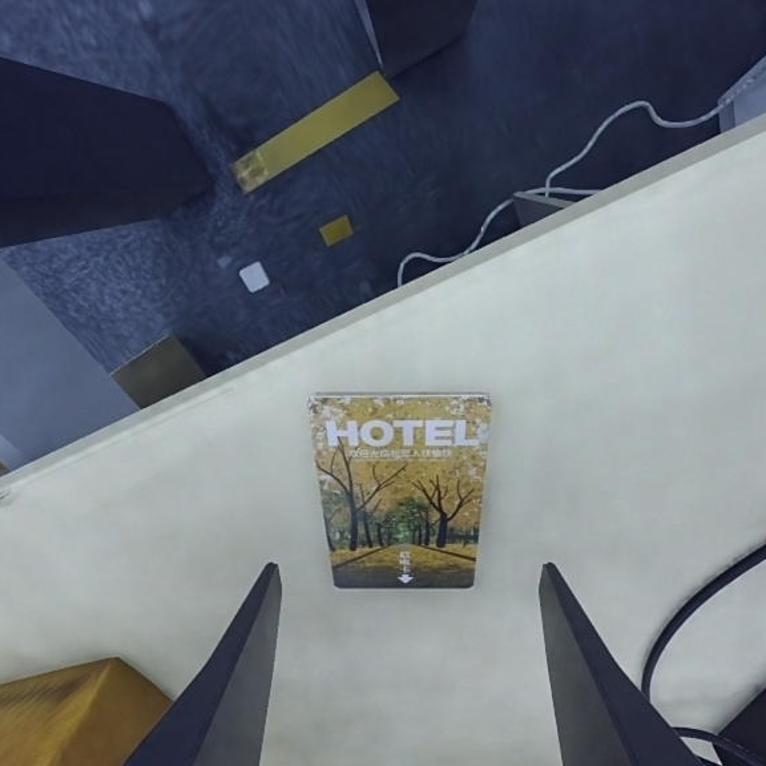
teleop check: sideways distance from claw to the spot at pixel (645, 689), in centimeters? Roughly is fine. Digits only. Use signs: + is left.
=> -11
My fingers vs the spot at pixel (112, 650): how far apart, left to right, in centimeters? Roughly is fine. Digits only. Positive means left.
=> 13
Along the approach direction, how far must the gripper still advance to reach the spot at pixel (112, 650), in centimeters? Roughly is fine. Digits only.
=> 3
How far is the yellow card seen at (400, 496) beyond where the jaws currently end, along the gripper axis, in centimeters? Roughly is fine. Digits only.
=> 2
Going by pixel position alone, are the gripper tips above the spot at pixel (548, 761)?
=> yes
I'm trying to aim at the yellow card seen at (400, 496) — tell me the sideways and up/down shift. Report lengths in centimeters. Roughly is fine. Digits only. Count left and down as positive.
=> (0, -1)
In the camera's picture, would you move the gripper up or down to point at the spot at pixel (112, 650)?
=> down
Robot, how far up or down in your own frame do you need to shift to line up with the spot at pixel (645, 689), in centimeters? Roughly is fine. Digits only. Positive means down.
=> 11
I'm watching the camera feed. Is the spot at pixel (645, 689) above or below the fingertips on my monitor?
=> below
